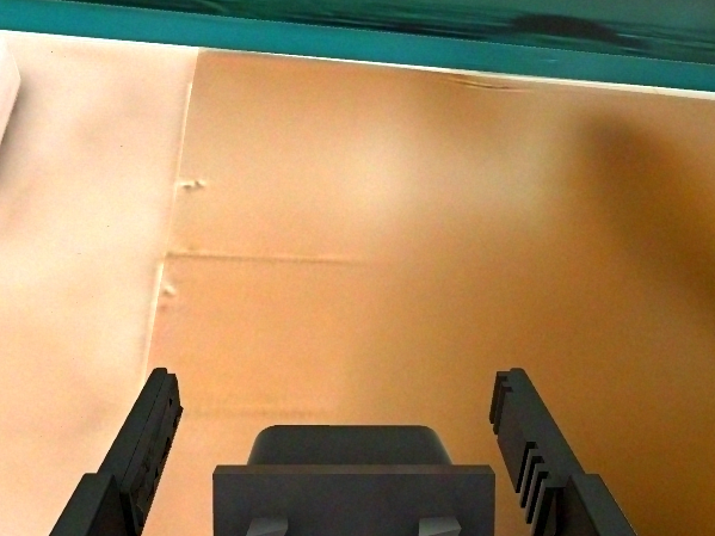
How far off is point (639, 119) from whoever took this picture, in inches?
It's roughly 17.5 in from the lens.

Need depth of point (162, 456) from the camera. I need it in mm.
131 mm.

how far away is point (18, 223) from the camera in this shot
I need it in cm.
Close to 27.4 cm.

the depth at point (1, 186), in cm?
Approximately 28.6 cm.

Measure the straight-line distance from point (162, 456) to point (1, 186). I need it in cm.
The distance is about 22.9 cm.

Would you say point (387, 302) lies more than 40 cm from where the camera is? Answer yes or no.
No.

